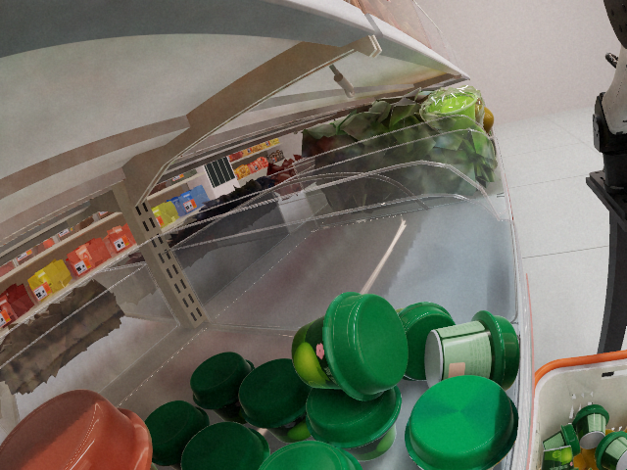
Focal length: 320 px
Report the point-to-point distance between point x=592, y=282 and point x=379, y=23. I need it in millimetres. 947mm
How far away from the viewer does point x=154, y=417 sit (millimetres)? 195mm
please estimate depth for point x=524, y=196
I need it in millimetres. 1395mm
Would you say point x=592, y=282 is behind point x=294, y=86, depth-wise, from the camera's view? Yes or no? Yes
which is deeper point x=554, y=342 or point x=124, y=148 Point x=554, y=342
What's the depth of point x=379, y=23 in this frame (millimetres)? 196mm
